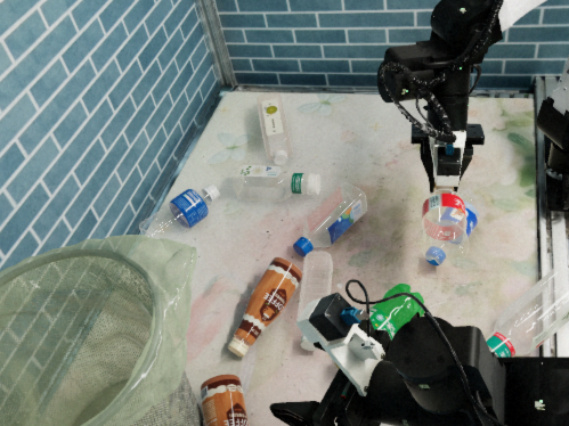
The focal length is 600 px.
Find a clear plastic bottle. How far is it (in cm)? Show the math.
Pixel: (439, 236)
Edges: (421, 226), (466, 226)
Size in the image = 466 - 421 = 45 px
Physical size ≈ 5.8 cm
Distance = focal length × physical size / size in the image = 600 × 5.8 / 45 = 77.3 cm
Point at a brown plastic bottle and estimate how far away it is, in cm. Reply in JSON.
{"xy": [221, 424], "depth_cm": 78.9}
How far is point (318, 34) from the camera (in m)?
1.370
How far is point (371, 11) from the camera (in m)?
1.294
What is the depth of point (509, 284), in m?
0.941
